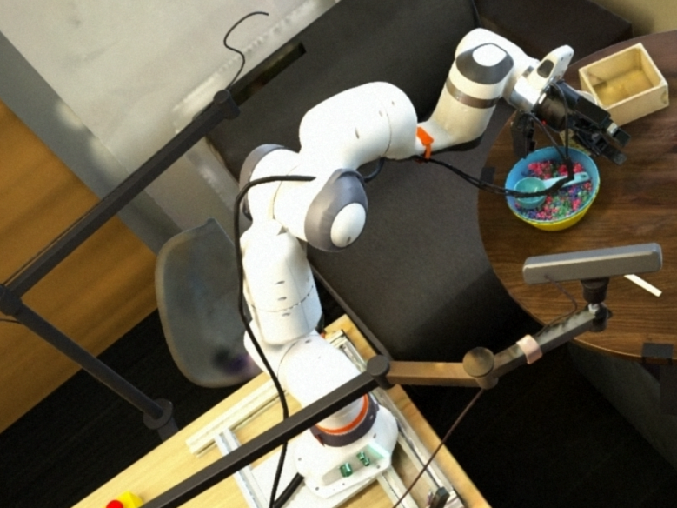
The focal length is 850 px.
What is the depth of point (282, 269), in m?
1.25
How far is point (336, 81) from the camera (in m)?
2.51
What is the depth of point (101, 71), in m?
2.61
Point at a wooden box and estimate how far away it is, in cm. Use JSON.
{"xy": [630, 73], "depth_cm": 174.4}
